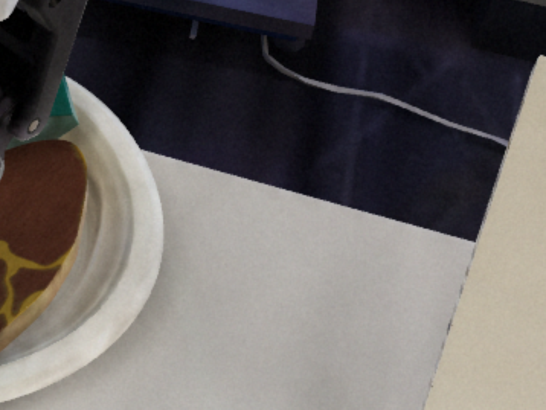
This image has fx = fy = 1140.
Behind point (478, 346), at a greater camera distance, sits point (292, 46), by 1.362 m.
Point (478, 346) and point (520, 337) sit about 0.010 m from each other.
From where the picture was taken, point (520, 337) is about 0.246 m away.
Of the two, point (267, 55) and point (446, 400), the farther is point (267, 55).
The scene depth at point (507, 244) is 0.262 m.
From point (292, 46) to point (505, 360) it is 1.386 m.
The segment joining point (267, 55) and point (446, 400) has a length of 1.383 m.
